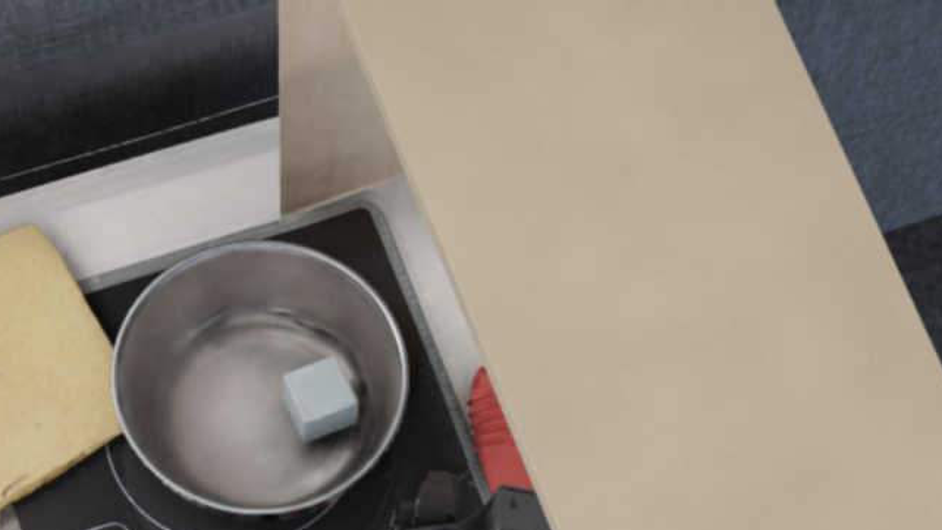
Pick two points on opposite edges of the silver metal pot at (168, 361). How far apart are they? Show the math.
True size: about 11.9 cm
Edges: (158, 479), (361, 276)
Size in pixels = sqrt((361 - 158)^2 + (479 - 276)^2) = 287 px
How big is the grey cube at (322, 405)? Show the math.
True size: about 3.1 cm
Edges: (307, 365), (333, 431)
Size in pixels = sqrt((333 - 307)^2 + (431 - 365)^2) = 71 px
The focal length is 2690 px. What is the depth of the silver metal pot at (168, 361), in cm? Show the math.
Depth = focal length * true size / size in pixels = 2690 * 11.9 / 287 = 111.5 cm
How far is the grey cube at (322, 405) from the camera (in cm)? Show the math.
Depth = focal length * true size / size in pixels = 2690 * 3.1 / 71 = 117.5 cm
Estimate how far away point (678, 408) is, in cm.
69.8
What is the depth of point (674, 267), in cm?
71.1
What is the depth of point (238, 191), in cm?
116.9
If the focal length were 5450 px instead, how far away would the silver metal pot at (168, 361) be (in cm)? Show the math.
Depth = focal length * true size / size in pixels = 5450 * 11.9 / 287 = 226.0 cm
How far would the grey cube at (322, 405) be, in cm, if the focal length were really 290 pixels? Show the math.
Depth = focal length * true size / size in pixels = 290 * 3.1 / 71 = 12.7 cm
